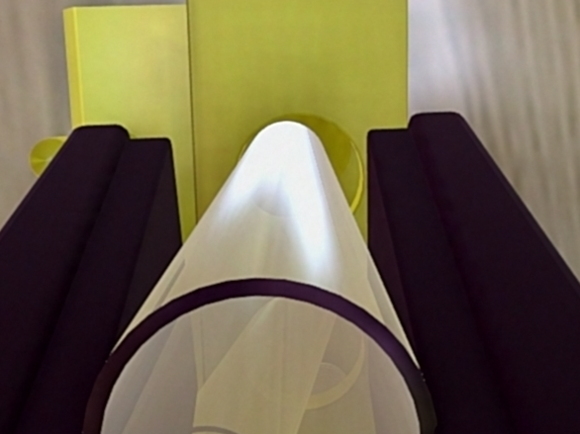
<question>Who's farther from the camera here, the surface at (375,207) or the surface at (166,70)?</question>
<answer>The surface at (166,70).</answer>
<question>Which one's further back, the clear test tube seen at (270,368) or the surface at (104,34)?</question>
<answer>The surface at (104,34).</answer>
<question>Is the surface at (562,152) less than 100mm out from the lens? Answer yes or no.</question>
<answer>No.</answer>
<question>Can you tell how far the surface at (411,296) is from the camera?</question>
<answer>49mm.</answer>
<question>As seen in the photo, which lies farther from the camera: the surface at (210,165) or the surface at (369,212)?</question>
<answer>The surface at (210,165).</answer>
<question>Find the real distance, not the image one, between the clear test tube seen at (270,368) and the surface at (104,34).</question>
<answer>190mm.</answer>
